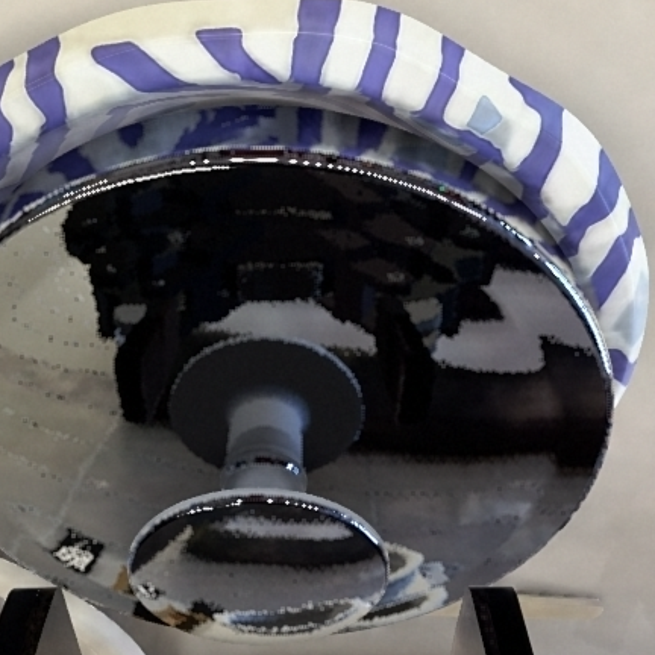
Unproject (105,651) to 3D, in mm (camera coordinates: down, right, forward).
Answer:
(110, -76, 242)

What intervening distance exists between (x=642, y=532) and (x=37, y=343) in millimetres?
217

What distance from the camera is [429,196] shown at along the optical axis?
98 millimetres

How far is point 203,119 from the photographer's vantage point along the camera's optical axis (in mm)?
101

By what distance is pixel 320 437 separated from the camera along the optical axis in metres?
0.123

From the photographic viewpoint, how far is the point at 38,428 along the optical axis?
122 mm

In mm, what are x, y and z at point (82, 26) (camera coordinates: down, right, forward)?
(-41, -34, 91)

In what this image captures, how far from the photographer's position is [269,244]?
0.330 ft

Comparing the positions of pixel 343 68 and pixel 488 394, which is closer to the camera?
pixel 343 68

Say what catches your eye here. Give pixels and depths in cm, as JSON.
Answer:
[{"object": "shiny lid", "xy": [420, 355], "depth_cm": 11.4}]

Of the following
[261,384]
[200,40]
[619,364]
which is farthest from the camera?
[619,364]

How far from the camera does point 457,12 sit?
0.414ft

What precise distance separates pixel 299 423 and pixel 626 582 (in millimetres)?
205

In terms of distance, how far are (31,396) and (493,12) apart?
10.8cm

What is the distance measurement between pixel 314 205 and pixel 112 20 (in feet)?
0.123

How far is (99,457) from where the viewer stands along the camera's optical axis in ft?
0.412

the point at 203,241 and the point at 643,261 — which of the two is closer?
the point at 203,241

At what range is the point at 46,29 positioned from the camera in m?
0.123
